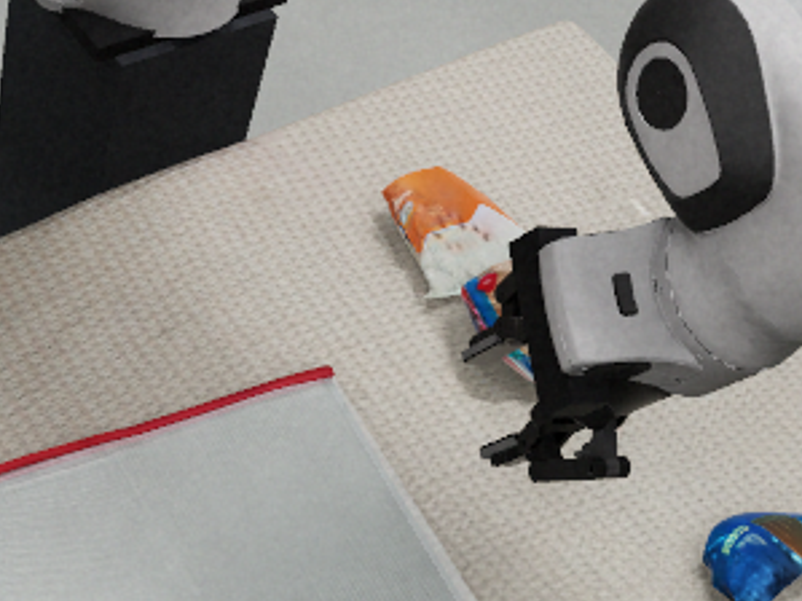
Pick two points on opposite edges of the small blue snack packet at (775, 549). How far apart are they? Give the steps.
True size ≈ 5.2 cm
Opposite edges: (749, 512), (797, 579)
Size in pixels = √((797 − 749)² + (579 − 512)²) = 82 px
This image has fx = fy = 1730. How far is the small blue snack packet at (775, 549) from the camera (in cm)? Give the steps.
Distance = focal length × true size / size in pixels = 1730 × 5.2 / 82 = 109.7 cm
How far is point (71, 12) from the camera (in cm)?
122.4
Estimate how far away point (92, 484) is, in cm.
101.0
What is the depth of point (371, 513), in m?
1.06
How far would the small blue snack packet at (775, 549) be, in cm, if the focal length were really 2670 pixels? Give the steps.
Distance = focal length × true size / size in pixels = 2670 × 5.2 / 82 = 169.3 cm
